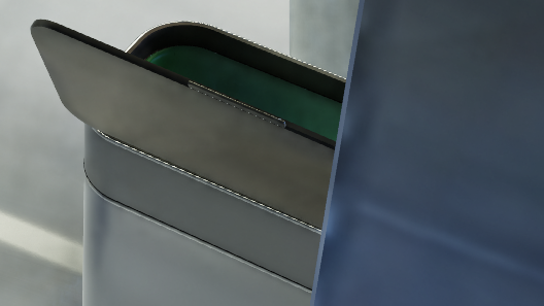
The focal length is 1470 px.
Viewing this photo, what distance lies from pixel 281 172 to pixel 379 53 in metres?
0.262

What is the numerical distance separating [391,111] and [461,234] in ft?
0.172

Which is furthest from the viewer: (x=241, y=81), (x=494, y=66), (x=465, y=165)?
(x=241, y=81)

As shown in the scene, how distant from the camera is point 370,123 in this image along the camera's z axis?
1.569 feet

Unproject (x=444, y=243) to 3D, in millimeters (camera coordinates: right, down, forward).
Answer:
(58, 31, 500)

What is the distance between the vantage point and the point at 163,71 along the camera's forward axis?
2.245 feet

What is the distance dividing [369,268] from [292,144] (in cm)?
16.4

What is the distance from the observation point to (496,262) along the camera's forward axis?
49.5cm

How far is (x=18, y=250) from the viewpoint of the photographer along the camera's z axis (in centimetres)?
101.1

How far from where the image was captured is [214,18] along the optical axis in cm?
120.7

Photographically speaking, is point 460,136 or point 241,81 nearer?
point 460,136

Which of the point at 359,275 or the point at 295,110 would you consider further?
the point at 295,110

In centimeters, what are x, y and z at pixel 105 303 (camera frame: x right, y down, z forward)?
(-10.1, 9.2, 89.4)

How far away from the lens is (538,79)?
1.441ft

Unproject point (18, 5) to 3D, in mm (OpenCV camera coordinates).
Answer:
(-207, -120, 1196)

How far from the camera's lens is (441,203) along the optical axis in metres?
0.488

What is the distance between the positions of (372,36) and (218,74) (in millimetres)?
429

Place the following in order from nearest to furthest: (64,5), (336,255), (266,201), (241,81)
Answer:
(336,255) < (266,201) < (241,81) < (64,5)

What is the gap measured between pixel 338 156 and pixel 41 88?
0.667 meters

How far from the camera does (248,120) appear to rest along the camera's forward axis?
678 mm

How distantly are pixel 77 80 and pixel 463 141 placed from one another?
0.320 m

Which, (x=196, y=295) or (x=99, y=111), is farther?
(x=196, y=295)

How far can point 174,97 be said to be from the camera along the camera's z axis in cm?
69.9
